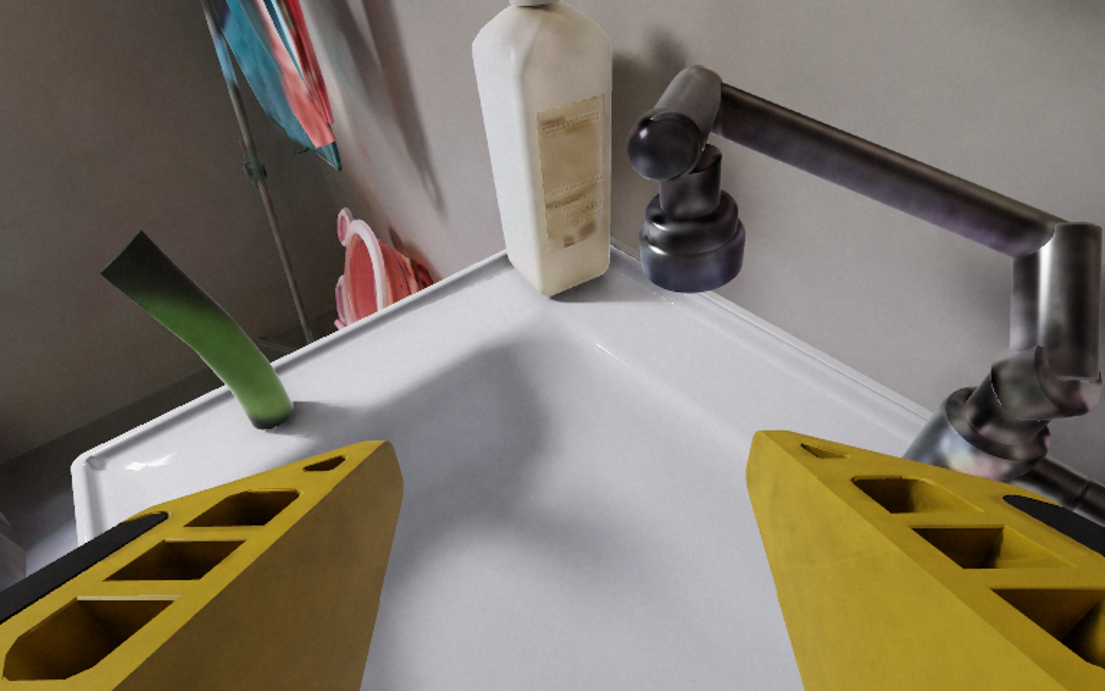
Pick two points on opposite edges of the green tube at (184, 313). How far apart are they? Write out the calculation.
Real size ≈ 15.5 cm
Endpoints: (120, 249), (288, 417)
Apparent size = sqrt((288 - 120)^2 + (417 - 249)^2) = 238 px
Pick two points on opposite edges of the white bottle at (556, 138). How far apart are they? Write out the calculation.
Real size ≈ 22.3 cm
Endpoints: (534, 6), (582, 283)
Apparent size = sqrt((582 - 534)^2 + (283 - 6)^2) = 281 px
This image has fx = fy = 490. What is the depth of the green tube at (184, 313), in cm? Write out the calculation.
Depth = focal length * real size / apparent size = 490 * 15.5 / 238 = 31.9 cm
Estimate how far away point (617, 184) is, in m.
0.473
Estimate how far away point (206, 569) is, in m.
0.065
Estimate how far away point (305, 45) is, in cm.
67.5
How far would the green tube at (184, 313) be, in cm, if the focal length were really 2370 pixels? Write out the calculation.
Depth = focal length * real size / apparent size = 2370 * 15.5 / 238 = 154.3 cm
